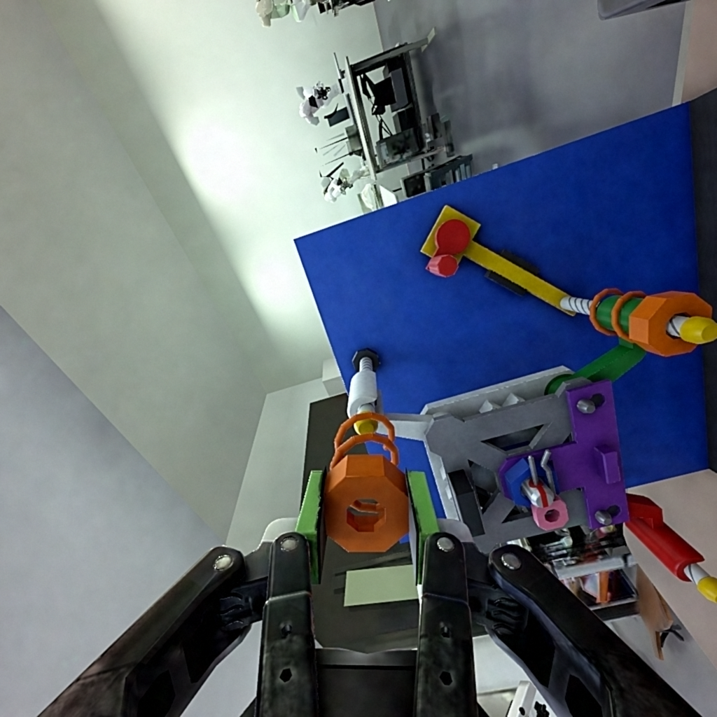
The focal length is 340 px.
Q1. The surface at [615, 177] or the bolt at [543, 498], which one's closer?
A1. The bolt at [543, 498].

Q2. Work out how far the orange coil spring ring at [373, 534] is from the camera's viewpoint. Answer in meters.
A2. 0.141 m.

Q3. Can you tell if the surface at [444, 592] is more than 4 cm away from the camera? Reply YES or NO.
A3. YES.

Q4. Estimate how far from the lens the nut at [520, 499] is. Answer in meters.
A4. 0.258 m.

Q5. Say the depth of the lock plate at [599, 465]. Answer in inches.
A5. 10.1 in.

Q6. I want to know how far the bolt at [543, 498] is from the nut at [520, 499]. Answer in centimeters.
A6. 2.0 cm.

